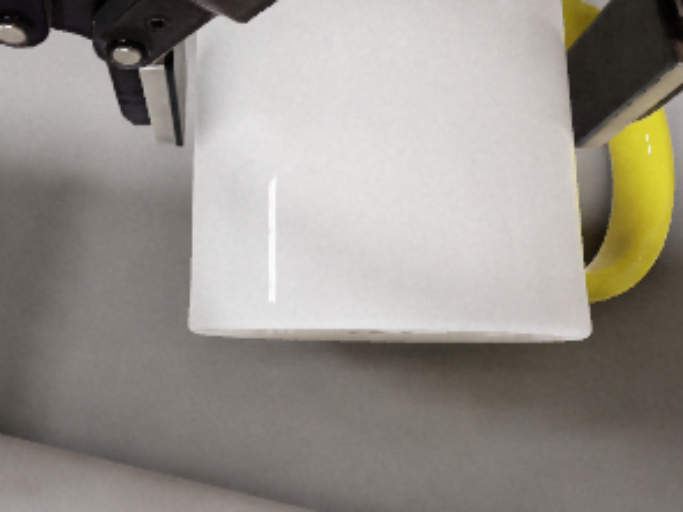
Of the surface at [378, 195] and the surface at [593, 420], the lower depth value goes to the surface at [378, 195].
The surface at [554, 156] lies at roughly 13 centimeters from the camera.
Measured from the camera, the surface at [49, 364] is 19 centimeters away.
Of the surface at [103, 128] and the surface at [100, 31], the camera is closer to the surface at [100, 31].
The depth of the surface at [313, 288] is 11 centimeters.
